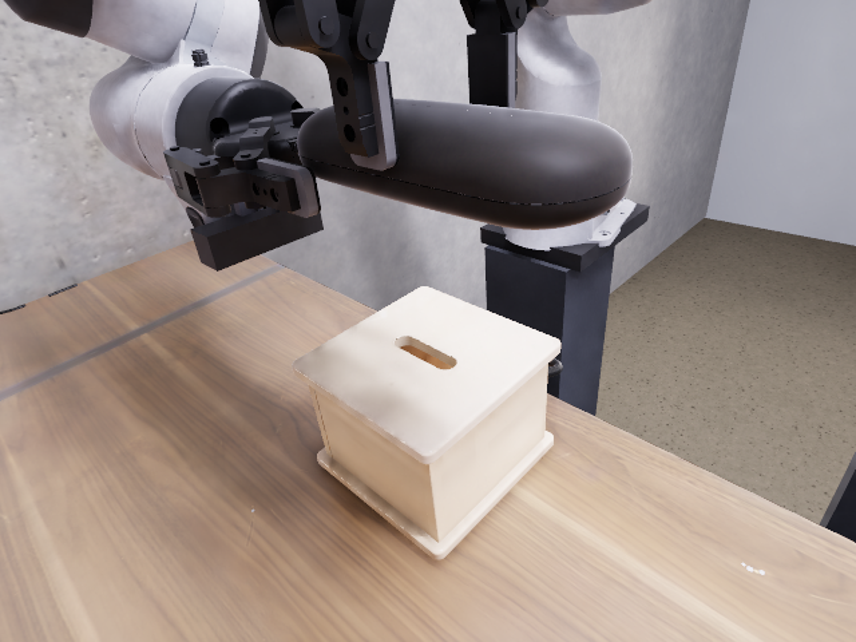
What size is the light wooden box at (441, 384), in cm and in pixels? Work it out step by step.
Real size ≈ 19.0 cm
Opposite edges: (344, 485), (505, 318)
Size in pixels = sqrt((505 - 344)^2 + (485 - 318)^2) = 232 px
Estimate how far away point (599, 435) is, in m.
0.470
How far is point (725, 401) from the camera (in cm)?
169.6
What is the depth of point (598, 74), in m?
0.653
